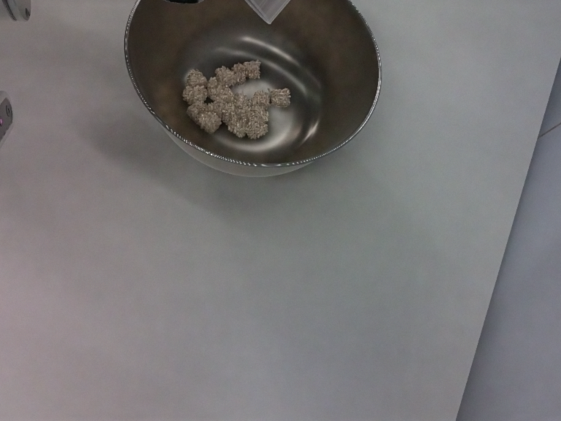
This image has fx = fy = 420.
which one closer to camera, the spot at pixel [130, 154] or the spot at pixel [1, 267]? Answer: spot at pixel [1, 267]
Next, the distance between the spot at pixel [188, 71] and the spot at pixel [130, 154]. Answer in metres. A rough figure will do. Answer: 0.10
Which is nearer to us in this shot, the spot at pixel [241, 188] or the spot at pixel [390, 32]? Answer: spot at pixel [241, 188]
What's the z-distance of the spot at pixel [369, 29] from the camera (metres)? A rough figure will do. Answer: 0.38
